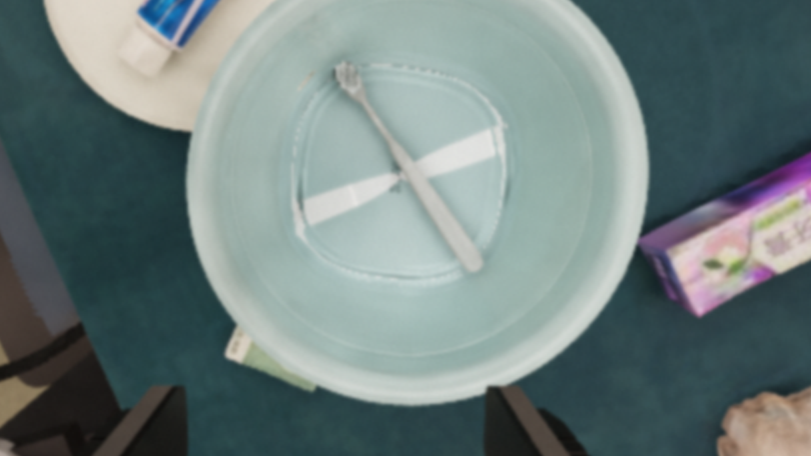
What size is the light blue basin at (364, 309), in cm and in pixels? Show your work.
Real span ≈ 25.6 cm
Opposite edges: (253, 340), (581, 12)
Apparent span = sqrt((581 - 253)^2 + (340 - 12)^2) = 464 px
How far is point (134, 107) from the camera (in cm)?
30.8
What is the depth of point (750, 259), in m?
0.302
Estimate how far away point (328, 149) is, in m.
0.325
